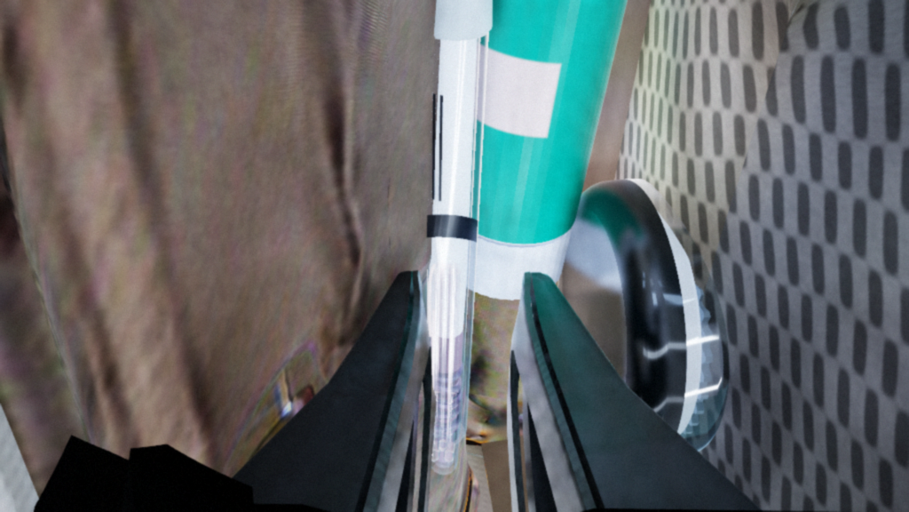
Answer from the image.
> left shift needed to align gripper with the spot at pixel 627,77?
No.
> aim check on the spot at pixel 416,109, tolerance 0.5 inches
No.
> Find: distance between gripper tips and the spot at pixel 499,119. (in inches) A rough figure will do.
1
> the depth at the spot at pixel 627,77, in inches? A rough figure will do.
5
> Estimate the distance between the camera and the spot at pixel 416,109. (in inches) A rough figure will do.
4
